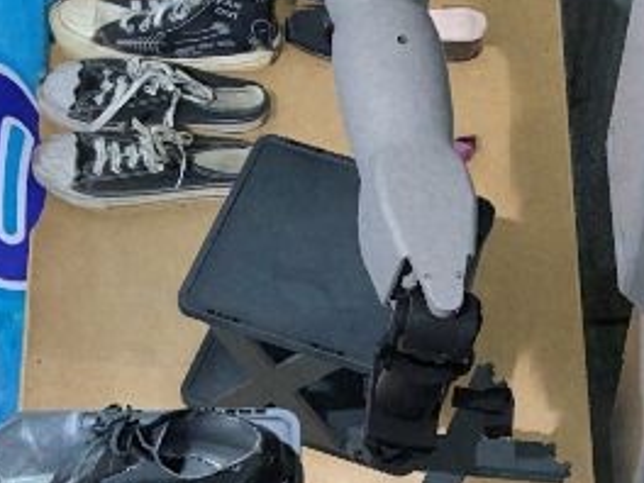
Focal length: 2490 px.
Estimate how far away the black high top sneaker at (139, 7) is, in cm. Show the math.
True size: about 27.6 cm
Endpoints: (49, 1), (280, 18)
Size in pixels = sqrt((280 - 49)^2 + (18 - 1)^2) = 232 px
Depth = focal length * true size / size in pixels = 2490 * 27.6 / 232 = 296.2 cm
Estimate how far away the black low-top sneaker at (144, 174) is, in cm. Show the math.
True size: about 10.0 cm
Endpoints: (138, 119), (148, 209)
Size in pixels = sqrt((148 - 138)^2 + (209 - 119)^2) = 91 px
Depth = focal length * true size / size in pixels = 2490 * 10.0 / 91 = 273.6 cm
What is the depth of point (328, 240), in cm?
255.0
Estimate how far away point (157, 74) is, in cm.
280.3
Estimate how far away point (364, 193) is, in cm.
225.2
